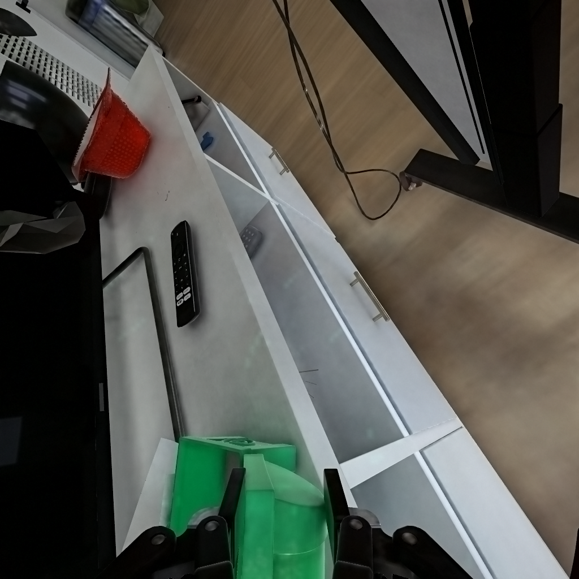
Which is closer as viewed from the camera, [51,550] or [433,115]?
[51,550]

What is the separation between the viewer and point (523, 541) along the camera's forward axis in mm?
432

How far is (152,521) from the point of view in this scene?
309mm

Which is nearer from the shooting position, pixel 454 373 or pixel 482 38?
pixel 482 38

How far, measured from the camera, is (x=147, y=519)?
12.19 inches

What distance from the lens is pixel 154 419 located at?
1.296 ft

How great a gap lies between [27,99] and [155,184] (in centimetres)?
35.1

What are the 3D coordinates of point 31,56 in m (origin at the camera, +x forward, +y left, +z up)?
(1.124, 0.959, 0.869)

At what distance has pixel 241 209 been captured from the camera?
65.5 cm

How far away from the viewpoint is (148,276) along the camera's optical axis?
0.476m

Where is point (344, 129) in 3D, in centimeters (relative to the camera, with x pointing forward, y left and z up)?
(111.9, -20.4, 59.2)

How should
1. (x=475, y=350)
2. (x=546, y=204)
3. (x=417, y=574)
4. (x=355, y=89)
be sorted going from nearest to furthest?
(x=417, y=574), (x=546, y=204), (x=475, y=350), (x=355, y=89)

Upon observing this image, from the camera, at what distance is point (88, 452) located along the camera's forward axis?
1.174 feet

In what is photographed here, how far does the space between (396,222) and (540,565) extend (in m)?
0.759

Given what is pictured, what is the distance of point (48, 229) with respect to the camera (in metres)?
0.040

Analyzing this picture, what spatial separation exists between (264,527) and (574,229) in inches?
29.18

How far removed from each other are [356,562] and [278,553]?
4.4cm

